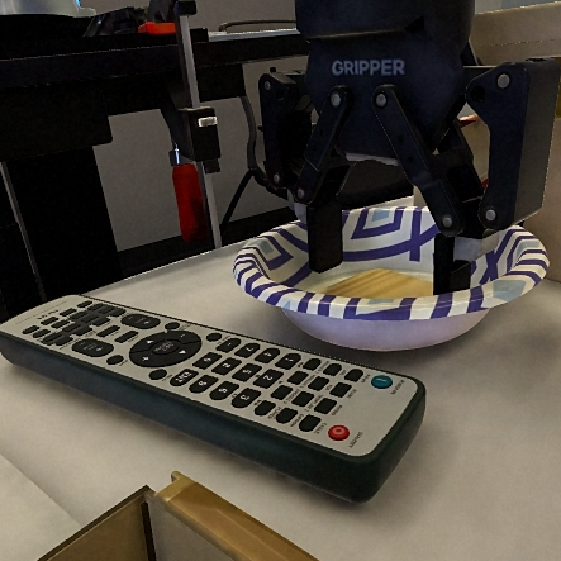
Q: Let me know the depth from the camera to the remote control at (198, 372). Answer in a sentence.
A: That's 0.201 m.
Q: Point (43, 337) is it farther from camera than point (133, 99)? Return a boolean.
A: False
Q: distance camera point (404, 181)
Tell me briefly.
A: 1.799 m from the camera.
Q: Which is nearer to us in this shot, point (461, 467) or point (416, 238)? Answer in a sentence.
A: That would be point (461, 467).
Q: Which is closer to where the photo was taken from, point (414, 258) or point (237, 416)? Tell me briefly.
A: Point (237, 416), I think.
